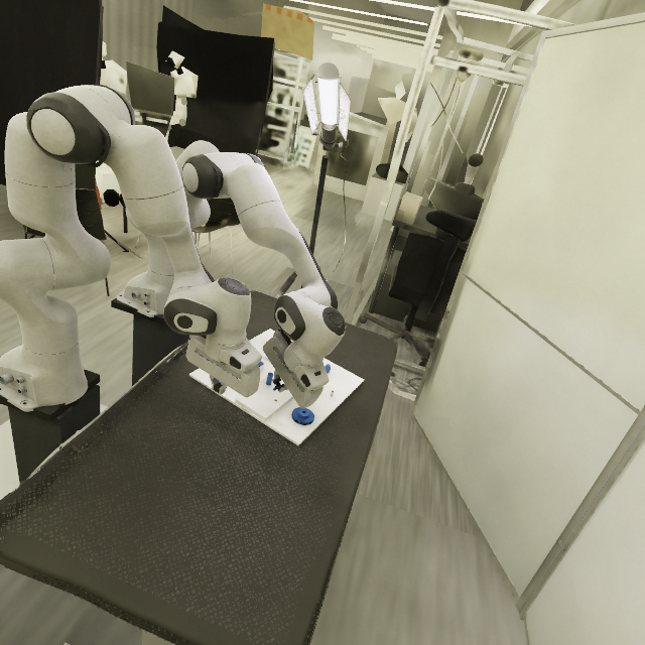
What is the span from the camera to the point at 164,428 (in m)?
1.087

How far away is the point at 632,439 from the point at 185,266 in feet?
4.298

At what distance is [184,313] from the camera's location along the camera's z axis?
919mm

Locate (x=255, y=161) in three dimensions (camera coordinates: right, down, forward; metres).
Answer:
(-0.171, -0.410, 1.143)

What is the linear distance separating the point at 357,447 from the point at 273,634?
496 mm

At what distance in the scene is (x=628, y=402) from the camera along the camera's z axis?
129.9 cm

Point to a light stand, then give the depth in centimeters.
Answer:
[330,109], 114.9 centimeters

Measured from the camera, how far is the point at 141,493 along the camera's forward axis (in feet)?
3.038

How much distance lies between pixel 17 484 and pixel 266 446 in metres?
0.920

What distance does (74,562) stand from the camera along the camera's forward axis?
78.2 centimetres

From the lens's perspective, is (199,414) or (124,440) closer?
(124,440)

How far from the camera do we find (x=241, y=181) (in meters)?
1.032

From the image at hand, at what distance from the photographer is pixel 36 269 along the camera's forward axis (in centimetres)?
88.2

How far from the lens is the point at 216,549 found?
0.860 metres

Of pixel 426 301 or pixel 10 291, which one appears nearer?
pixel 10 291

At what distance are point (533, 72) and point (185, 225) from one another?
147.0 centimetres

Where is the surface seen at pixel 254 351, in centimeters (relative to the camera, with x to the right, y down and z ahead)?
(-15.5, 6.5, 102.1)

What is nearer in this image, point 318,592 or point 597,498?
point 318,592

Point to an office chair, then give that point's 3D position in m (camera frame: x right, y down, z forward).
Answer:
(420, 265), at (0.630, -0.365, 2.873)
